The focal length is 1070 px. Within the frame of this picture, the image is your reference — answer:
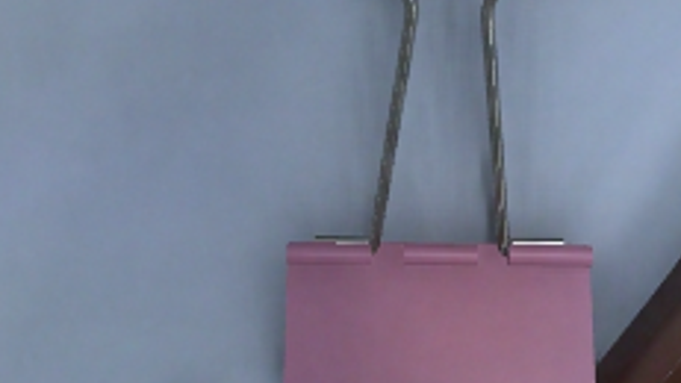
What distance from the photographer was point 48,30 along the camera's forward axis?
0.169m

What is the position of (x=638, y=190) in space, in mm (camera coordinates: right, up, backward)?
(50, 0, -178)

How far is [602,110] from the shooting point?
172 mm

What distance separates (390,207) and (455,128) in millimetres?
18

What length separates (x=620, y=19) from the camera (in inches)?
6.56

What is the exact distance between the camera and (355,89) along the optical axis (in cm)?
17.2

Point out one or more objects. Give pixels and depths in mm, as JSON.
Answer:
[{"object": "pink binder clip", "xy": [405, 319], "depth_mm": 174}]

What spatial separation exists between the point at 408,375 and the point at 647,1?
70 millimetres

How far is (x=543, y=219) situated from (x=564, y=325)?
0.061 ft

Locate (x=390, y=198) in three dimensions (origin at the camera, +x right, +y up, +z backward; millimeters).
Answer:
(8, -1, -179)

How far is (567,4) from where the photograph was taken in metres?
0.166

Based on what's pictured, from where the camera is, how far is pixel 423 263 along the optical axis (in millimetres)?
175

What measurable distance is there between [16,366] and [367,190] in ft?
0.229

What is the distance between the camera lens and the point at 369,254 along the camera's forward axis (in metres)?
0.175

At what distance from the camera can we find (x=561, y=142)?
0.175 meters
